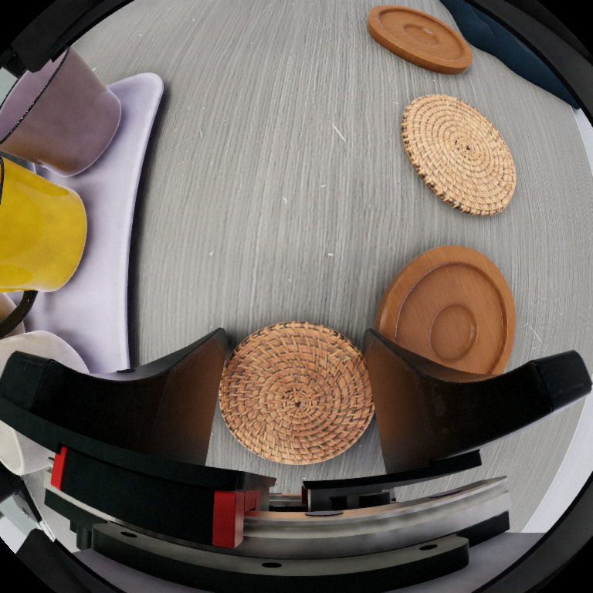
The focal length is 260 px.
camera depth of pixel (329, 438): 14.7 centimetres
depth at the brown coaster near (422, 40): 14.3 centimetres
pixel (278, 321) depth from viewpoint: 15.3 centimetres
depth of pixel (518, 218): 15.0 centimetres
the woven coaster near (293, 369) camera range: 14.6 centimetres
